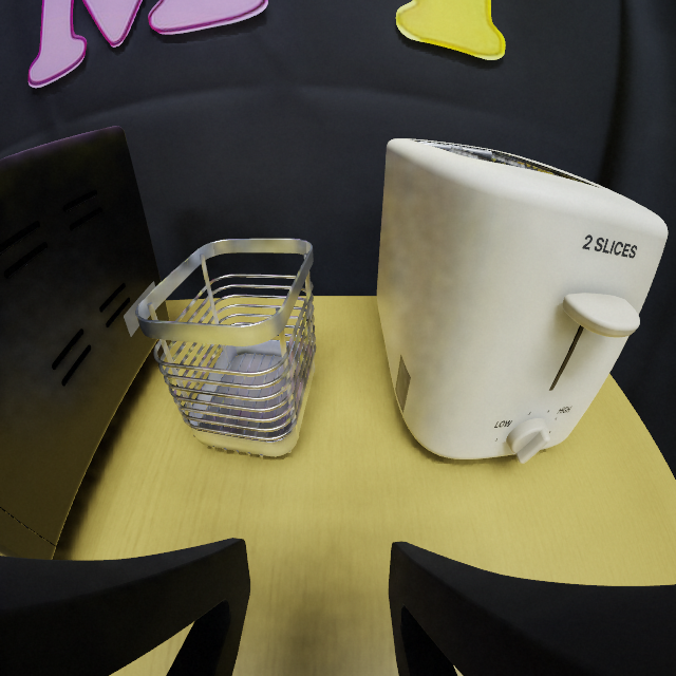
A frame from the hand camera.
est. distance the silver wire basket at (245,412) to the white toaster at (506,279) (cm) = 17.8
camera range to the white toaster at (506,279) (cm) = 10.9
depth to the silver wire basket at (245,412) (cm) = 21.3
the surface at (296,390) range from camera (cm) = 18.0
true distance the surface at (642,449) to the surface at (244,369) (cm) = 33.3
depth gap the surface at (642,449) vs the surface at (288,314) (cm) = 2.8
